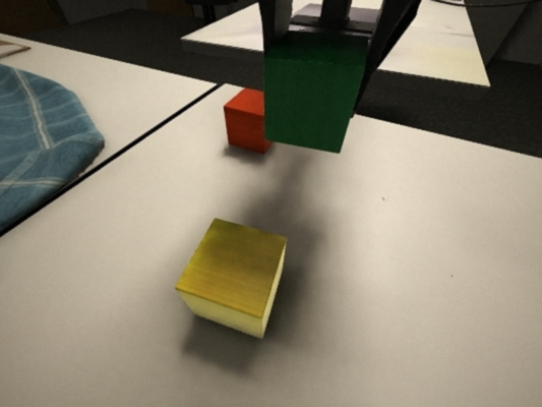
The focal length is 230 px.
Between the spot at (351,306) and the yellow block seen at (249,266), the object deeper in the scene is the spot at (351,306).
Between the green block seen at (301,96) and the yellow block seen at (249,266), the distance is 0.099 m.
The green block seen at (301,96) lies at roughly 0.127 m from the camera.
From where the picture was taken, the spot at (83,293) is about 0.168 m away.
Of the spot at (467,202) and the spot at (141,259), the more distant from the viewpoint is the spot at (467,202).
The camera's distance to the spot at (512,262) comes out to 0.196 m.
